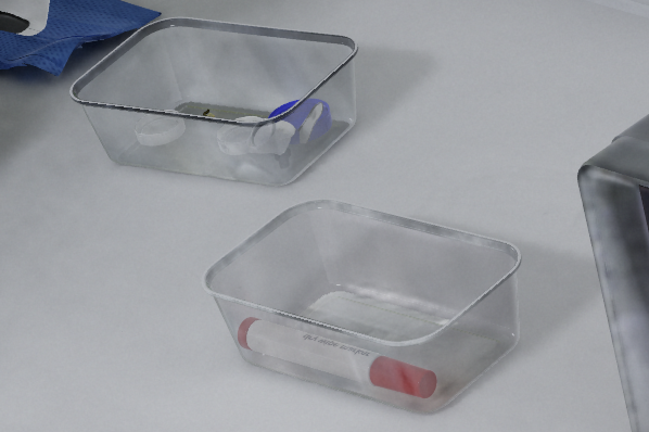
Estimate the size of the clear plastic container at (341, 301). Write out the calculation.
Physical size ≈ 18.1 cm
Edges: (211, 264), (517, 341)
Size in pixels = √((517 − 211)² + (341 − 264)²) = 316 px
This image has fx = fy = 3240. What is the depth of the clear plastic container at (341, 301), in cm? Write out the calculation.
Distance from the camera = focal length × physical size / size in pixels = 3240 × 18.1 / 316 = 185.6 cm
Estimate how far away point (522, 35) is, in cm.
206.9
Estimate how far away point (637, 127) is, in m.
1.397
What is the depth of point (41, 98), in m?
2.139
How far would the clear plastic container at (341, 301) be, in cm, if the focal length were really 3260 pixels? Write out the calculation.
Distance from the camera = focal length × physical size / size in pixels = 3260 × 18.1 / 316 = 186.7 cm
